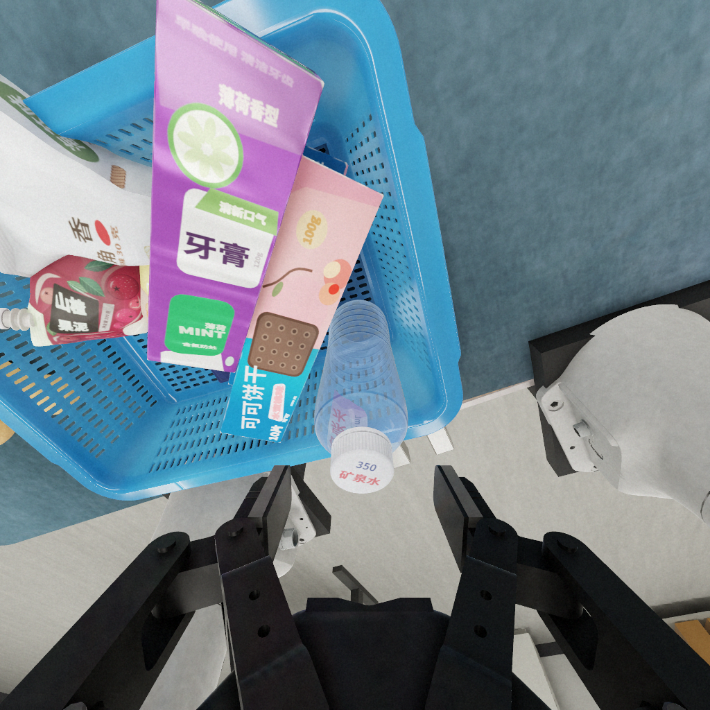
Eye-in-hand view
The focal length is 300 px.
Tell me the distance between the purple toothpaste box at pixel (209,254) and the red pouch at pixel (113,310). [centimetres]
11.9
How much more distant than the red pouch at pixel (113,310) is pixel (104,392) (centimetres)?
7.8
Which is at a greater distance from the camera, the purple toothpaste box at pixel (209,254) or pixel (673,318)?
pixel (673,318)
What's the 3D distance pixel (104,392) to the clear water bottle at pixel (362,375) (centimetres)?
27.7
